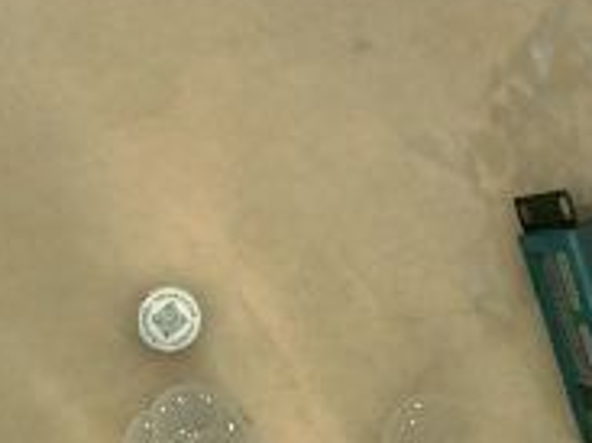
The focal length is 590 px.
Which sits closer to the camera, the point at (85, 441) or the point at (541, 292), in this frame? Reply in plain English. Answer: Looking at the point at (85, 441) and the point at (541, 292), what sits nearer the lens is the point at (85, 441).
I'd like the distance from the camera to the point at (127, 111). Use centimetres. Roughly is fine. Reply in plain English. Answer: The point at (127, 111) lies at roughly 29 centimetres from the camera.
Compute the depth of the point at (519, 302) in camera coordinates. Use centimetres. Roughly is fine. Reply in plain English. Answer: Judging by eye, the point at (519, 302) is 33 centimetres from the camera.
